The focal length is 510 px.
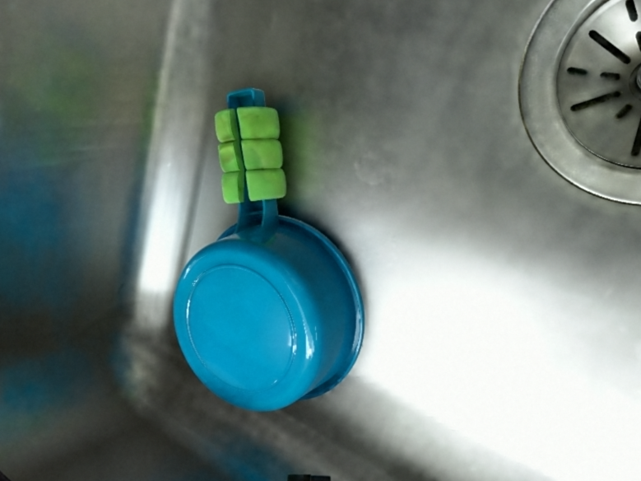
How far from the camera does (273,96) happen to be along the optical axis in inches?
12.47

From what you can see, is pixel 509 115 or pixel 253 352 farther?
pixel 253 352

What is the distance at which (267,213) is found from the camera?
0.301m

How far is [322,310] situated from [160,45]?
0.658 feet

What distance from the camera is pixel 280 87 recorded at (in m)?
0.314

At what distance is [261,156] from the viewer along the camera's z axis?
0.289m

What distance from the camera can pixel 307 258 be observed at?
11.12 inches

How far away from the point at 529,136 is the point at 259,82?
16.4cm

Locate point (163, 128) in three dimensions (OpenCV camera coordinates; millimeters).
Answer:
(-106, -75, 345)

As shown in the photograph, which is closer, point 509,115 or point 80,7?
point 509,115

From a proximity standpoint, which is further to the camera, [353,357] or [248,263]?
[353,357]

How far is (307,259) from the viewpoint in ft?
0.923

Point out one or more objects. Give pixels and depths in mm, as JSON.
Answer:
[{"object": "plastic pan", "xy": [241, 301], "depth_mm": 280}]

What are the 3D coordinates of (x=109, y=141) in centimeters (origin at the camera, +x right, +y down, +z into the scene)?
(-13.2, -6.2, 32.0)

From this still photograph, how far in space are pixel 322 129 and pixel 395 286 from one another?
3.97 inches

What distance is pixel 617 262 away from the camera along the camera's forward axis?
0.778 ft

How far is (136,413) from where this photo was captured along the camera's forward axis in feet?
1.168

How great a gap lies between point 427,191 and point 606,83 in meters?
0.100
